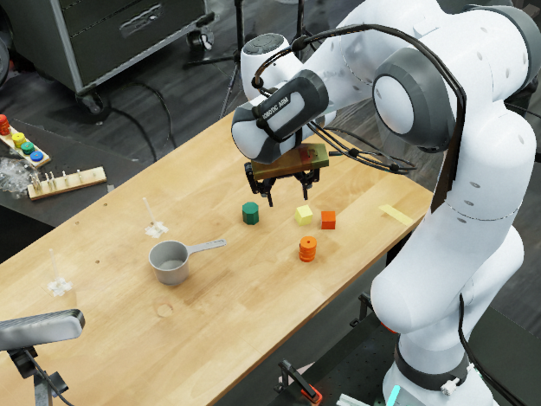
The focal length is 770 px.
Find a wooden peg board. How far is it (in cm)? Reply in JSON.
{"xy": [93, 177], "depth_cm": 219.9}
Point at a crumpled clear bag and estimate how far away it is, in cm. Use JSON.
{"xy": [9, 174], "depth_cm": 216.8}
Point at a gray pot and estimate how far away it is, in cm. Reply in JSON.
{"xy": [164, 264], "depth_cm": 170.8}
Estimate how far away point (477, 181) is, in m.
0.905
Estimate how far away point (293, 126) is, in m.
1.103
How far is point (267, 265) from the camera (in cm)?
171.0
